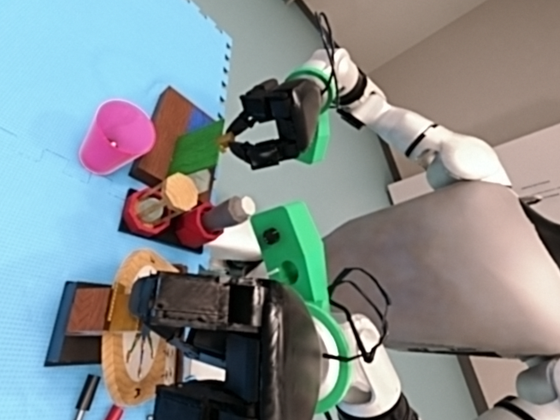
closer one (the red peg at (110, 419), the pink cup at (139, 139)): The red peg
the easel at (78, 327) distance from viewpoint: 17.7 cm
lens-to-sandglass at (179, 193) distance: 31.6 cm
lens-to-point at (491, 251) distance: 40.1 cm
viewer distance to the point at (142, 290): 16.6 cm
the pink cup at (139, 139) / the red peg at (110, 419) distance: 30.2 cm
